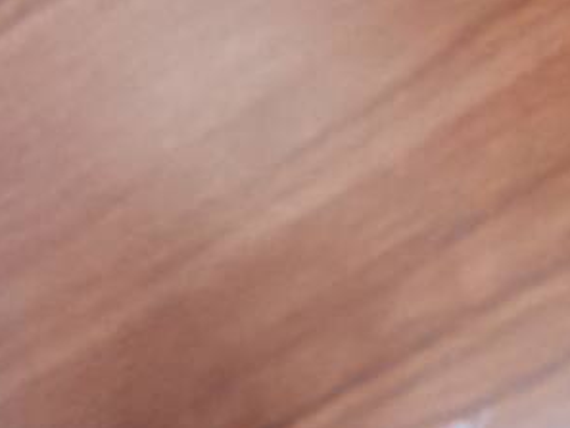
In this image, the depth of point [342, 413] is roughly 13 centimetres.
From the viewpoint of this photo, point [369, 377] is 13 centimetres away.
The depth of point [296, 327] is 13 centimetres.
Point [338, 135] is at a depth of 13 centimetres.
